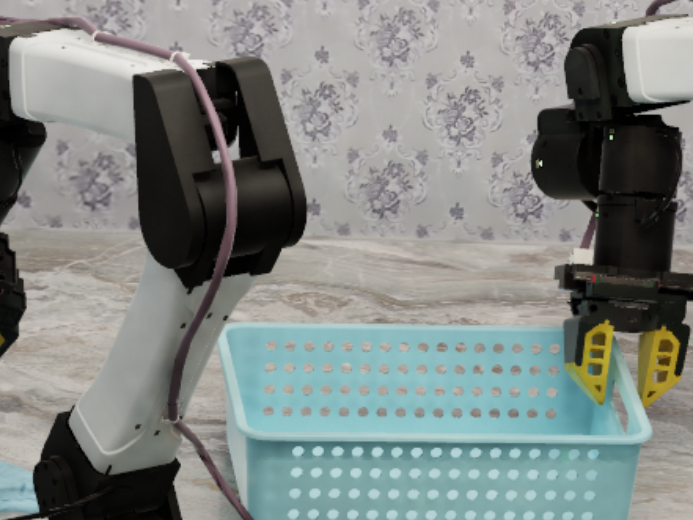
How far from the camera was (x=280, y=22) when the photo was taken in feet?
15.407

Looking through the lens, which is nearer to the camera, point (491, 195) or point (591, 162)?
point (591, 162)

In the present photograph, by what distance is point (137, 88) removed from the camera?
149.09 inches

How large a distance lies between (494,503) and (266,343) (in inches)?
9.59

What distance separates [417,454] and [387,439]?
19.2 centimetres

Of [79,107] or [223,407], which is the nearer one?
[79,107]

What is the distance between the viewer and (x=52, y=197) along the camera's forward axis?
473.5 centimetres

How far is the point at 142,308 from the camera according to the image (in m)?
3.868

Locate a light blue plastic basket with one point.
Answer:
(316, 492)

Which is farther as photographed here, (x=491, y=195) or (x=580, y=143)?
(x=491, y=195)

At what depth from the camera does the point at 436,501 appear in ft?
13.679

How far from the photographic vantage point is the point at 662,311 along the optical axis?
4.268 meters

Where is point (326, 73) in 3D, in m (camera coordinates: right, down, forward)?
(-0.016, -0.149, 4.714)

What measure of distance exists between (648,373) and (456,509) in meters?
0.201

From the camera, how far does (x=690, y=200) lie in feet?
15.673

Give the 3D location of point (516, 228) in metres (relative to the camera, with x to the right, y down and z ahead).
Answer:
(0.137, -0.025, 4.775)

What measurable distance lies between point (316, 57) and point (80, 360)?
0.383 metres

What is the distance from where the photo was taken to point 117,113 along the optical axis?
385.4cm
